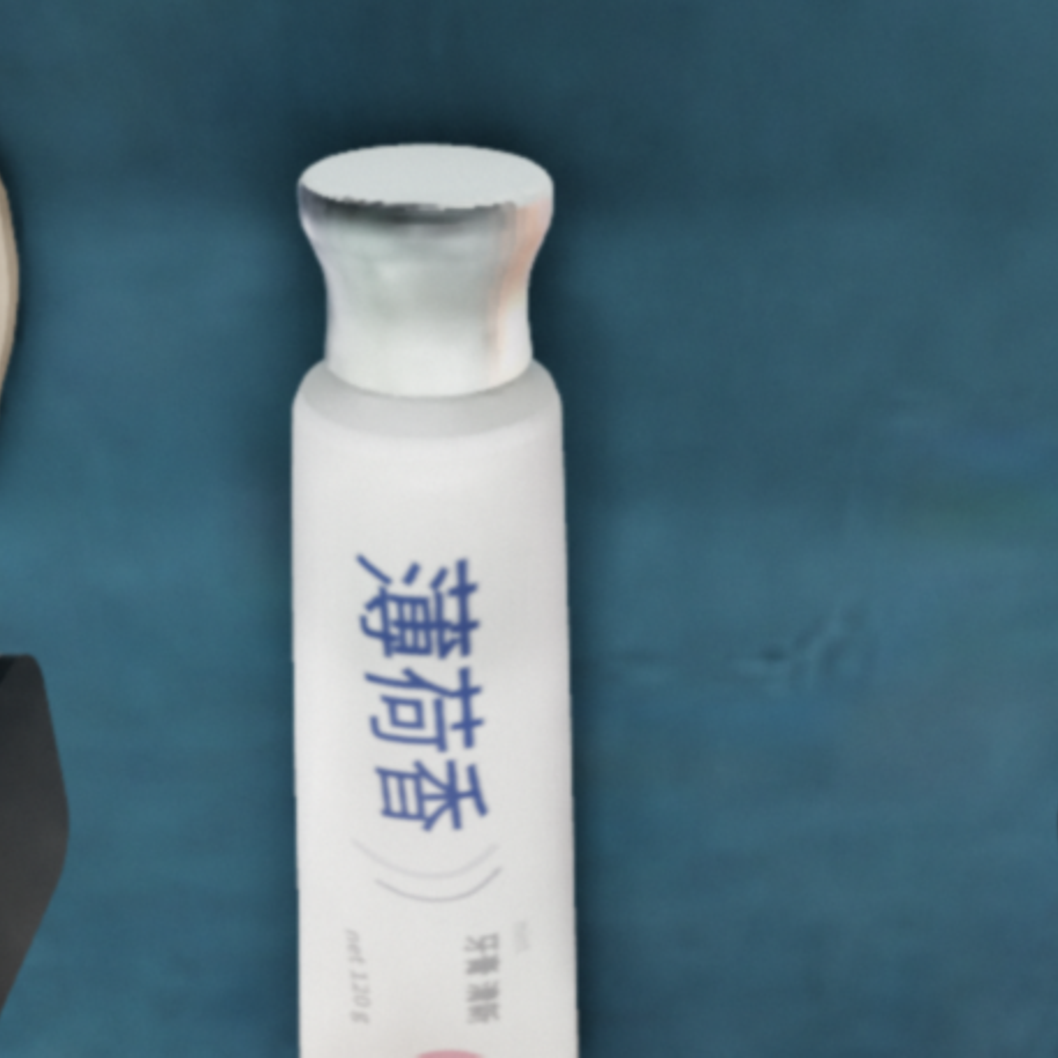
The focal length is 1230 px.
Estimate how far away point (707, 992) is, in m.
0.227
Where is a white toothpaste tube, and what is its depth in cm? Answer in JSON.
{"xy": [406, 841], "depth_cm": 17.8}
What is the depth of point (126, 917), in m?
0.220
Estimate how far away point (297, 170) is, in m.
0.162
